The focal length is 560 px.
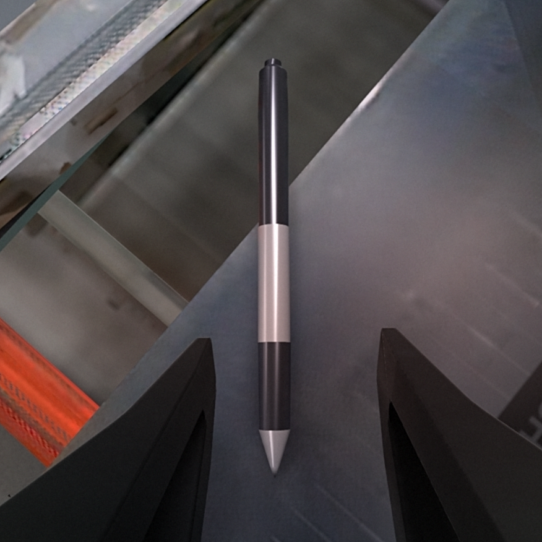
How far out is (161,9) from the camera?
7.73 inches

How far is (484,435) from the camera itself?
70 mm

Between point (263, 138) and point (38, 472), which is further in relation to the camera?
point (38, 472)

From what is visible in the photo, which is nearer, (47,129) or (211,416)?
(211,416)

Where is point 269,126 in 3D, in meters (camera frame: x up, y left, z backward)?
(0.049, 0.000, -0.189)

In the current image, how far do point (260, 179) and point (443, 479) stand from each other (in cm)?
13.3

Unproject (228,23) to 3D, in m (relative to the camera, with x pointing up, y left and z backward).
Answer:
(0.091, 0.015, -0.206)

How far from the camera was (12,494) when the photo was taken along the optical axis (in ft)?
2.298

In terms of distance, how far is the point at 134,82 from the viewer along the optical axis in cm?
19.2

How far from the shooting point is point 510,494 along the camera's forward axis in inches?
2.29

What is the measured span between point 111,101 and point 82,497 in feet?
0.505

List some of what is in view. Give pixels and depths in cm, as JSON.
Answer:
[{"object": "marker pen", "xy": [278, 383], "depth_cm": 17.4}]

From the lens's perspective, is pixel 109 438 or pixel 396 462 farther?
pixel 396 462

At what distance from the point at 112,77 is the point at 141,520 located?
151 millimetres

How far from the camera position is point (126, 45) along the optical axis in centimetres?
19.4

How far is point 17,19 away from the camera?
0.185 metres

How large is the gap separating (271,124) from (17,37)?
8.6cm

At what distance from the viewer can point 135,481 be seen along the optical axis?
67mm
